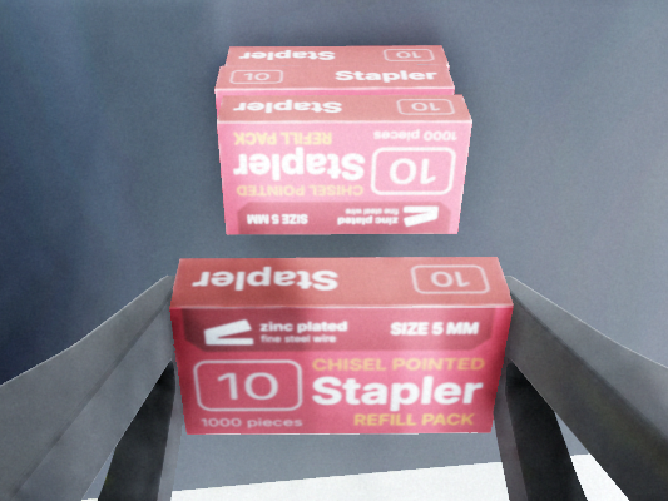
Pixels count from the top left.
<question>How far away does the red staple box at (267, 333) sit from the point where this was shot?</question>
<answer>11.3 cm.</answer>
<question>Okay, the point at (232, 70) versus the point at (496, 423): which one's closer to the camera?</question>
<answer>The point at (496, 423) sits closer.</answer>
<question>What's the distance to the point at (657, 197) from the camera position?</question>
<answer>That's 20.8 cm.</answer>
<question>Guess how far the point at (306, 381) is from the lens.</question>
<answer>Its depth is about 11.8 cm.</answer>
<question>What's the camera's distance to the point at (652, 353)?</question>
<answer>Estimated at 24.3 cm.</answer>
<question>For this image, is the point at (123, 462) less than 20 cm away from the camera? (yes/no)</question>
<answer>yes</answer>
